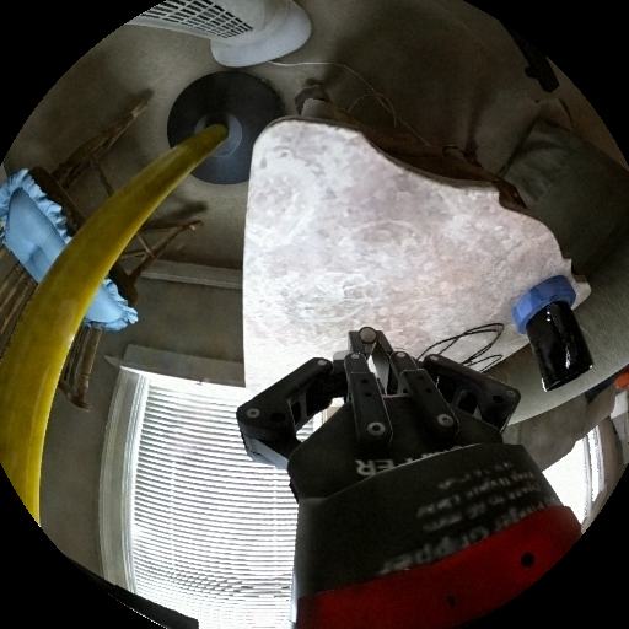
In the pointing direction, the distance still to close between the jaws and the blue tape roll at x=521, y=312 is 7 centimeters.
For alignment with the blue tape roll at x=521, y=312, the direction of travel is right.
